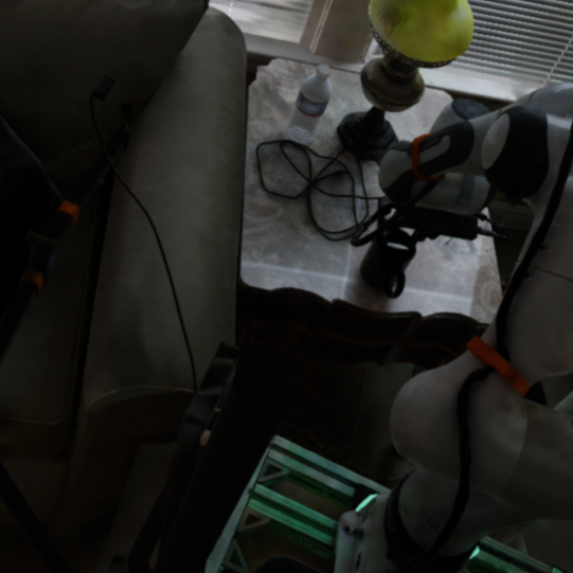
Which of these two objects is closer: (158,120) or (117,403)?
(117,403)

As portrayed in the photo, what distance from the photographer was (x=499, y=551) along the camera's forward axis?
4.536 feet

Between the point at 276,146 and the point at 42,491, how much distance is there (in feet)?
2.70

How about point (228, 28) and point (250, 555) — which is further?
point (228, 28)

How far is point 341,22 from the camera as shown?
216.2 centimetres

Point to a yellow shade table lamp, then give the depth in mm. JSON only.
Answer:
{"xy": [431, 30], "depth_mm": 1704}

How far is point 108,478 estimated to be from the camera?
174.6 cm

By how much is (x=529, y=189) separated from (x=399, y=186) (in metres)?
0.40

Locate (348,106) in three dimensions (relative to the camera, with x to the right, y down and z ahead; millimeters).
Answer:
(140, -403, 2106)

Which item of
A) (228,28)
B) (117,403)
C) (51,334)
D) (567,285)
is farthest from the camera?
(228,28)

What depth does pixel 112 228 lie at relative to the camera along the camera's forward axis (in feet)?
5.44

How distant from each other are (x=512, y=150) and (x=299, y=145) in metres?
0.98

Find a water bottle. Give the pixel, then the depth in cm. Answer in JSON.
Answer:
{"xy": [314, 100], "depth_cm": 188.7}

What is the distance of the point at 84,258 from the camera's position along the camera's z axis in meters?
1.80

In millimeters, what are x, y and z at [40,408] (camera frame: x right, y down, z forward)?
(-412, 202, 1611)

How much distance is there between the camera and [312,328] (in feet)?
6.24

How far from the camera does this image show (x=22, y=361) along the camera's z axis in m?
1.64

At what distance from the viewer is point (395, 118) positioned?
212.2 cm

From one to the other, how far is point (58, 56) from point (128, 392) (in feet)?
2.03
